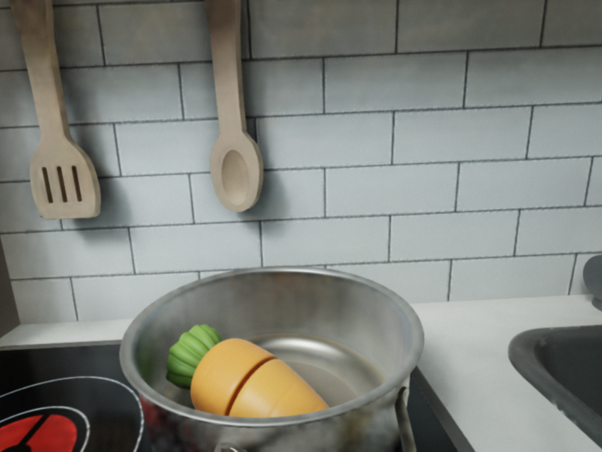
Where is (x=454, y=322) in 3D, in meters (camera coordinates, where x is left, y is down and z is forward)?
(-0.108, 0.069, 0.247)

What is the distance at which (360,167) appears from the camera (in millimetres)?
248

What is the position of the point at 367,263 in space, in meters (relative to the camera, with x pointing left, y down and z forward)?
(-0.051, 0.029, 0.266)

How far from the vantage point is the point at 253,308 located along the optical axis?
0.204 m

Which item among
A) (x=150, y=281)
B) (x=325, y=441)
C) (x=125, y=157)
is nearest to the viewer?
(x=325, y=441)

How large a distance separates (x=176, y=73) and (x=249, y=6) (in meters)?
0.065

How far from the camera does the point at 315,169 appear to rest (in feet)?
0.807

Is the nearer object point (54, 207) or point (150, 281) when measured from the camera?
point (54, 207)

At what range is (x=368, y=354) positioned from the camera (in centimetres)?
18.3

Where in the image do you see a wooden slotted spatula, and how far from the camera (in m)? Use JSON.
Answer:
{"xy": [66, 165], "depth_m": 0.209}

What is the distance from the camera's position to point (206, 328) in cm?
16.1

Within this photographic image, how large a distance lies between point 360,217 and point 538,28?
0.564 feet

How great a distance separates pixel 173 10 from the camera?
8.49 inches

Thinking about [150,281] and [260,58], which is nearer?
[260,58]

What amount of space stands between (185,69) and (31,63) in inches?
3.55

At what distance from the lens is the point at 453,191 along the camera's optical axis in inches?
10.16

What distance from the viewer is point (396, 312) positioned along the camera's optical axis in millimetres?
156

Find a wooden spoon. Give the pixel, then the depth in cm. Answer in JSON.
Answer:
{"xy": [244, 171], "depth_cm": 22.1}

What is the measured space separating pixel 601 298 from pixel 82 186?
369mm
